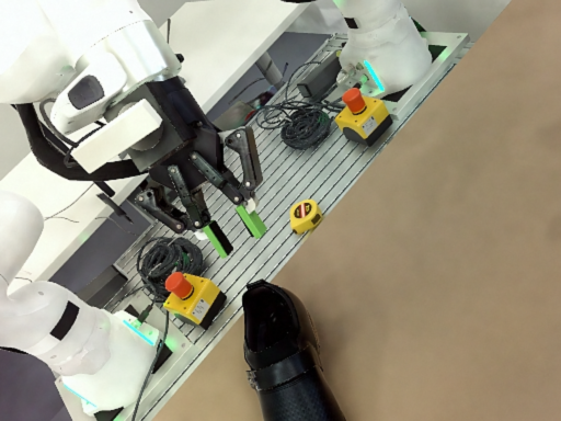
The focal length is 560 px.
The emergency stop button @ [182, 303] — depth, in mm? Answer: 987
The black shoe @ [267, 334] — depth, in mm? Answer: 681
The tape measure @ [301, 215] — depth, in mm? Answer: 1030
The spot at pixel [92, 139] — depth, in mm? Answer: 438
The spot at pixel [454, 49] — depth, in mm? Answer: 1135
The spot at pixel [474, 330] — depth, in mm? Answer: 585
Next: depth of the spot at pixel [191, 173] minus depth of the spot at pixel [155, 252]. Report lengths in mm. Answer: -629
